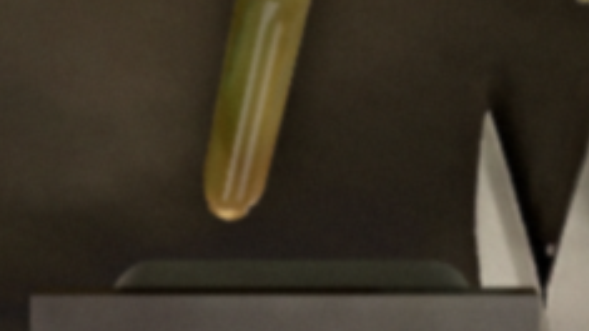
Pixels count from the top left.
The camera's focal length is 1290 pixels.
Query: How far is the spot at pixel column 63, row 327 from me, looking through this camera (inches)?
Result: Estimated at 2.7 inches.
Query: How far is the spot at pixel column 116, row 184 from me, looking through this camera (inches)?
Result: Estimated at 12.5 inches.
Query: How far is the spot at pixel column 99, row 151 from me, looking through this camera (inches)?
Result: Estimated at 12.2 inches.
